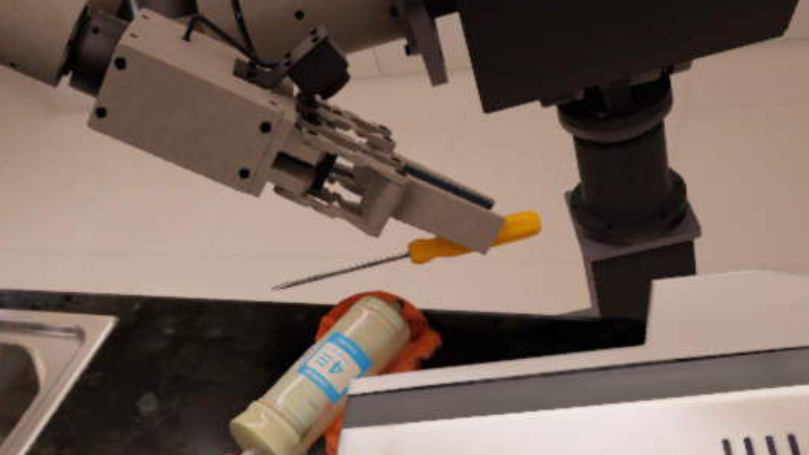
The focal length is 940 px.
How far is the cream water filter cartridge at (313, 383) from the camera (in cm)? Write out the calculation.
True size ≈ 5.4 cm
Opposite edges: (295, 365), (341, 411)
Size in the image = √((341 - 295)² + (411 - 365)²) = 65 px
Distance from the camera = focal length × true size / size in the image = 940 × 5.4 / 65 = 78.1 cm
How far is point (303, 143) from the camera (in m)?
0.409
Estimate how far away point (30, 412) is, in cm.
95.2
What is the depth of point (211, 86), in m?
0.395
